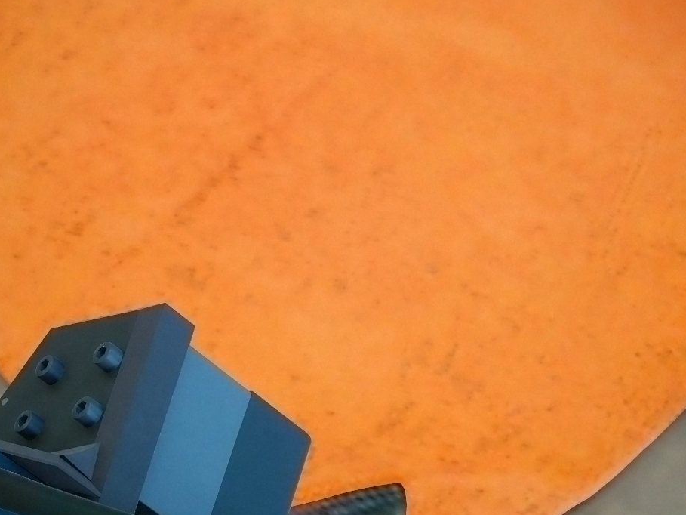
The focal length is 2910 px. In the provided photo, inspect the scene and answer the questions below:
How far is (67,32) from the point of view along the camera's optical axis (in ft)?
3.159

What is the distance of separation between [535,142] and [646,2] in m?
0.066

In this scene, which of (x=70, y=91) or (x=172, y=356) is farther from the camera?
(x=70, y=91)

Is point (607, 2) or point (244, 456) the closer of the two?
point (244, 456)

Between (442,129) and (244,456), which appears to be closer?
(244,456)

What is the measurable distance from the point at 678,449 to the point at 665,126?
0.376 ft

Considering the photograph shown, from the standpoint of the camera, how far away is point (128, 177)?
0.934 metres

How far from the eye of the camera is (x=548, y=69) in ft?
3.110

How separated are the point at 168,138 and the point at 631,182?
0.150 m

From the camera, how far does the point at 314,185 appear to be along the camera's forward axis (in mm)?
930

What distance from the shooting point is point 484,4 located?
962mm

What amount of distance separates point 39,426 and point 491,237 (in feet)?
1.304

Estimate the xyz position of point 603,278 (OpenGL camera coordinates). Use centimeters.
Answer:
(8.1, -0.6, -90.9)

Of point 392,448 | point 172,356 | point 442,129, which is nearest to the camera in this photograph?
point 172,356

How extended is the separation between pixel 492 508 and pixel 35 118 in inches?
8.02

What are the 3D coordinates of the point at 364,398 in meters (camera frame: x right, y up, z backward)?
(0.007, -0.043, -0.891)

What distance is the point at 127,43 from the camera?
0.960 metres

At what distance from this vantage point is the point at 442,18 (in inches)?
37.76

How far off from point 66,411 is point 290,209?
39.6cm

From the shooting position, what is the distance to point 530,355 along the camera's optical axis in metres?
0.896

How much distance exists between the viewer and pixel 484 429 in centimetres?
88.4

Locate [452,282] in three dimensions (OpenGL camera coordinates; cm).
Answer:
(3.4, -0.8, -91.0)

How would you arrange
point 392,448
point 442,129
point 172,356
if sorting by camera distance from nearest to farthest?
point 172,356
point 392,448
point 442,129
